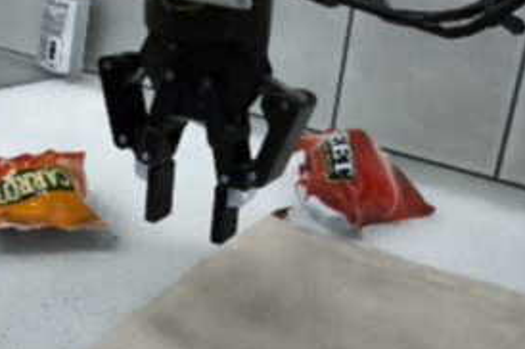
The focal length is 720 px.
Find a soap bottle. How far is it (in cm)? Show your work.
Location: (66, 60)
Opposite edges: (42, 23), (85, 28)
Span in the image = √((85 − 42)² + (28 − 23)²) = 43 px
Real span ≈ 6.3 cm
Distance = focal length × real span / span in the image = 720 × 6.3 / 43 = 105.5 cm
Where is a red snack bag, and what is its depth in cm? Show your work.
Location: (365, 179)
Opposite edges: (353, 128), (368, 224)
Span in the image = √((368 − 353)² + (224 − 128)²) = 97 px
Real span ≈ 8.7 cm
Distance = focal length × real span / span in the image = 720 × 8.7 / 97 = 64.6 cm
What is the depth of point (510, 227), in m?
0.693
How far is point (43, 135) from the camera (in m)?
0.774
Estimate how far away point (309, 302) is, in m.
0.501
